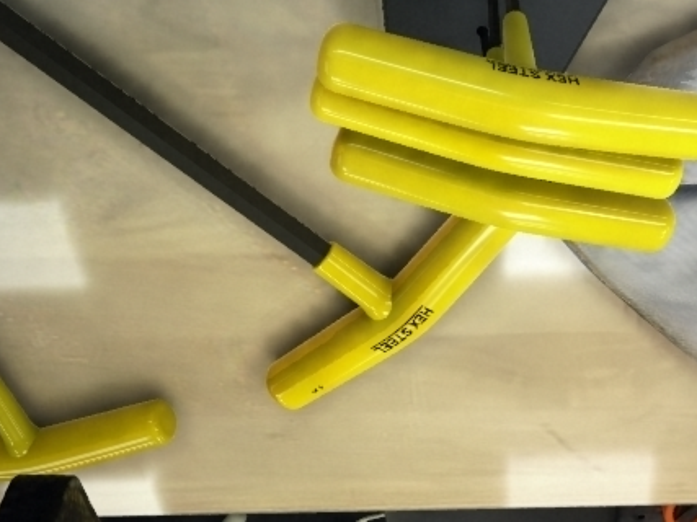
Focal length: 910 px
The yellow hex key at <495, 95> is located 0.069 m from the end effector's fingertips.
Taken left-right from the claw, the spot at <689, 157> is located 0.043 m to the right.
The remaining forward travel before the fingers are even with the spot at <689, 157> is 0.072 m.
